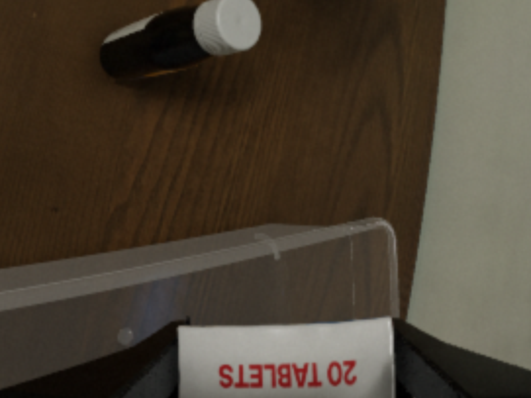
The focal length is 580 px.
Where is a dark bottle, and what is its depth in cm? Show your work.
Location: (161, 53)
Edges: (148, 16), (162, 74)
Apparent size = √((162 - 148)² + (74 - 16)²) = 60 px
Physical size ≈ 3.3 cm
Depth = focal length · physical size / apparent size = 580 · 3.3 / 60 = 31.9 cm
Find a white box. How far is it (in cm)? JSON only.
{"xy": [228, 393], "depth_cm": 12.2}
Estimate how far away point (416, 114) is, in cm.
60.0
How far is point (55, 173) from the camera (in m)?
0.330
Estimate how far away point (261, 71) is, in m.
0.451
